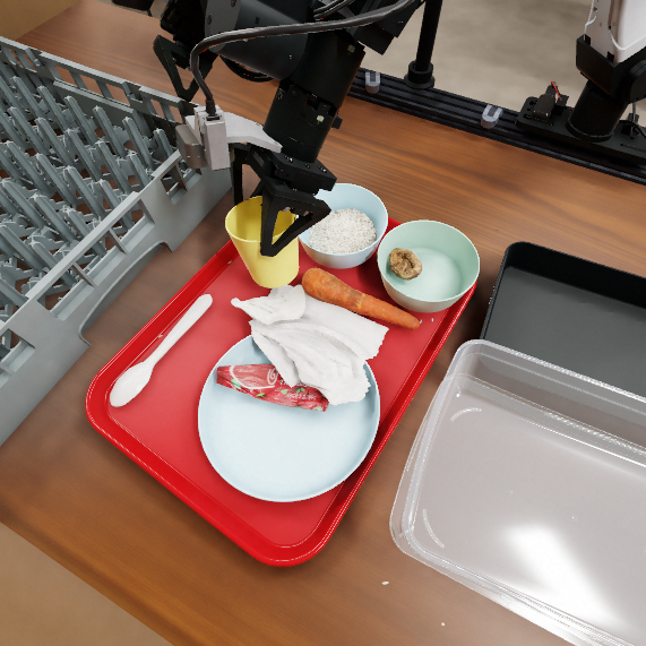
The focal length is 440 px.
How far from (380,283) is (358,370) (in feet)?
0.45

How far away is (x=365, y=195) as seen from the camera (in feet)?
1.85

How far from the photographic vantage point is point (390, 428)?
0.44 m

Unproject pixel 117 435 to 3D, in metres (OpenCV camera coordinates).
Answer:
(-0.208, 0.113, 0.458)

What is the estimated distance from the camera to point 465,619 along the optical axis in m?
0.38

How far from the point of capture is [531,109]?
638 mm

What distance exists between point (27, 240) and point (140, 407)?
10.92 inches

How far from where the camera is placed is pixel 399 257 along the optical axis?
21.30 inches

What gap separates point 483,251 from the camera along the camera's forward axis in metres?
0.57

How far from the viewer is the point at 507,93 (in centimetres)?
194.5

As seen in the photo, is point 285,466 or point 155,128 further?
point 155,128

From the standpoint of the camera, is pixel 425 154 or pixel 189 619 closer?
pixel 189 619

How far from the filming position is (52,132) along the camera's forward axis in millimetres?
605

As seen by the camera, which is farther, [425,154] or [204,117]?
[425,154]

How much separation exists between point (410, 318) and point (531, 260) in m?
0.18

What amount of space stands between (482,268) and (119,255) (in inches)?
17.60

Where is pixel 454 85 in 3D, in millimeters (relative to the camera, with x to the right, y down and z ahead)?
(622, -1121, 1987)

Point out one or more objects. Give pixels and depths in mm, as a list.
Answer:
- clear plastic bin [640, 500]: 407 mm
- orange carrot [332, 285]: 508 mm
- white crumpled napkin [333, 352]: 471 mm
- red snack wrapper [260, 387]: 469 mm
